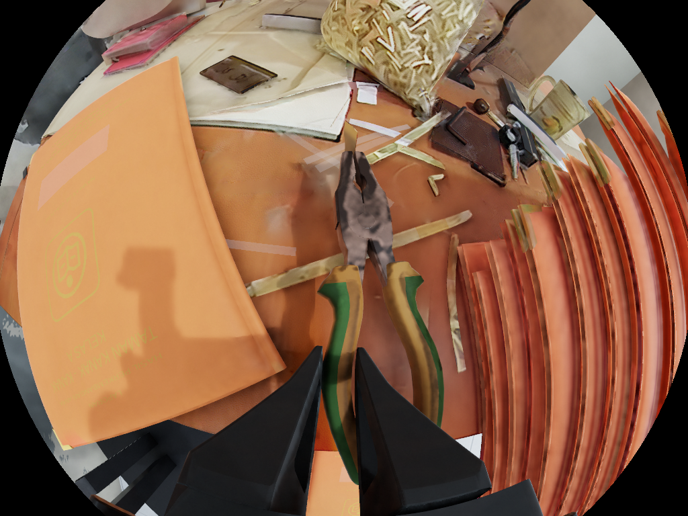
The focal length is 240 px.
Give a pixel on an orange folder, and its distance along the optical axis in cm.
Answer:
(145, 258), 11.1 cm

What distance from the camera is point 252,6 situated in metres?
0.246

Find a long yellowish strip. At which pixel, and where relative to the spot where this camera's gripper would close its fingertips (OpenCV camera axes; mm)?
(278, 281), offset (-37, -31, 37)

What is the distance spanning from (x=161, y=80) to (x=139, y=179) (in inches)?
5.09

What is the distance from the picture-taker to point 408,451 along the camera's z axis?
0.037m

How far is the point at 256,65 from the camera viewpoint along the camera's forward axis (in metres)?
0.184

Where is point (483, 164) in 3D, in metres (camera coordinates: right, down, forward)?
(0.143, -0.096, 0.207)

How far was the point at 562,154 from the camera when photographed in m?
0.230

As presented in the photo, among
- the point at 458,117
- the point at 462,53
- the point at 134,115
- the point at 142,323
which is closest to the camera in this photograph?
the point at 142,323

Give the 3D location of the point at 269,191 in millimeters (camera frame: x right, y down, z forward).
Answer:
(-51, -46, 157)

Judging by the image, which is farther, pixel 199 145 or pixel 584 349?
pixel 199 145

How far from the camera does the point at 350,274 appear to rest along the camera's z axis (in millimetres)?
106

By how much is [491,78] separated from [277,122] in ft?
1.388

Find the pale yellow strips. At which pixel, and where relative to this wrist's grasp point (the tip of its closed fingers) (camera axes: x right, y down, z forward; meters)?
(413,134), offset (0.064, -0.154, 0.086)

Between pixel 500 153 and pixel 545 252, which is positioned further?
pixel 500 153

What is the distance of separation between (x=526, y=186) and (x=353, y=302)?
267mm

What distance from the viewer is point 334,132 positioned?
0.597ft

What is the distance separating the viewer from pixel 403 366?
143 millimetres

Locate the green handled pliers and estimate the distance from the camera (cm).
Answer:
(366, 230), 11.5 cm

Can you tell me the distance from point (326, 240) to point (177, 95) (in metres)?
0.196

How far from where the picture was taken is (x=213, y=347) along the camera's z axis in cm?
10.9
